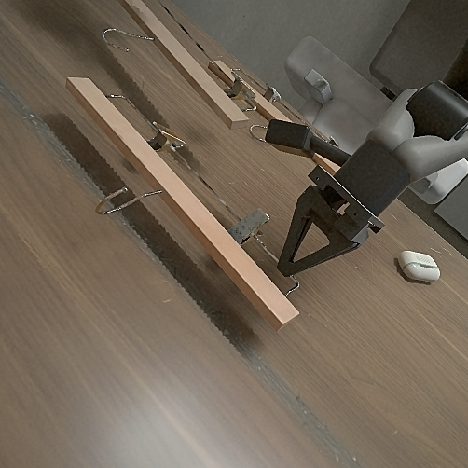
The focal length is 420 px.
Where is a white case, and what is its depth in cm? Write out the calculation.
Position in the image: (416, 269)
Edges: (399, 262), (438, 270)
Apparent size = sqrt((438 - 399)^2 + (270 - 262)^2) = 40 px
Real size: about 5.7 cm
Distance = focal length * real size / apparent size = 420 * 5.7 / 40 = 59.9 cm
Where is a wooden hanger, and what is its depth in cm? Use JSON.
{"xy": [204, 84], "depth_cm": 50.4}
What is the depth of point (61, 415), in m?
0.293
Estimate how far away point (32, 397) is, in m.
0.293
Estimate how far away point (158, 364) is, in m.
0.348
